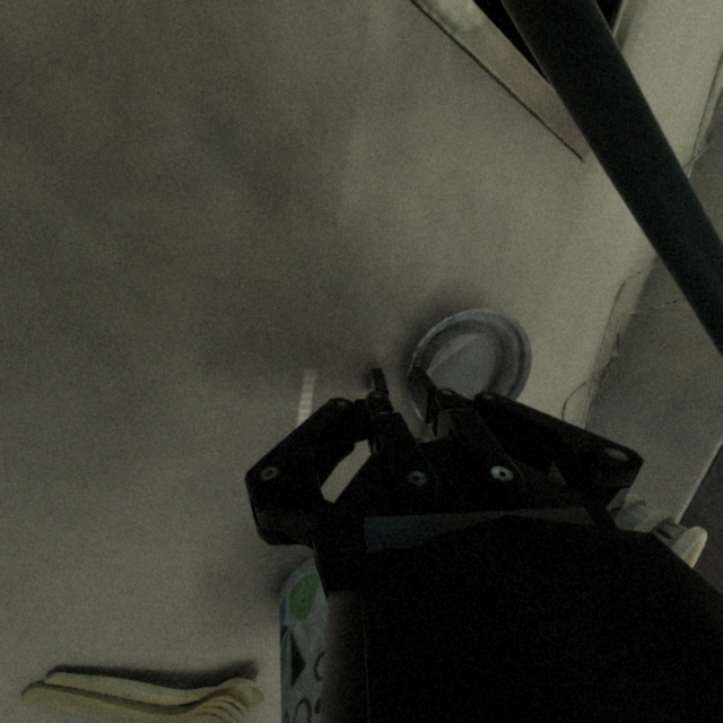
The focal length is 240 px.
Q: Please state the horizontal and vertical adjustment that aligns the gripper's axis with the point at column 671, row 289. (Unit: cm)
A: 34 cm right, 5 cm up
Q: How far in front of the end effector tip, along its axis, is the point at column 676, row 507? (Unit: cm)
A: roughly 2 cm
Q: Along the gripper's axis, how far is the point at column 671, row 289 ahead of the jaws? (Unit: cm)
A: roughly 12 cm
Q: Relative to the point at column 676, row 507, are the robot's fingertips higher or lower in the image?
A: higher
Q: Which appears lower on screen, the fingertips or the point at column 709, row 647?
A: the point at column 709, row 647
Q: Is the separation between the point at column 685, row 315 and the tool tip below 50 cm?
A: yep
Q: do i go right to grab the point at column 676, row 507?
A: yep
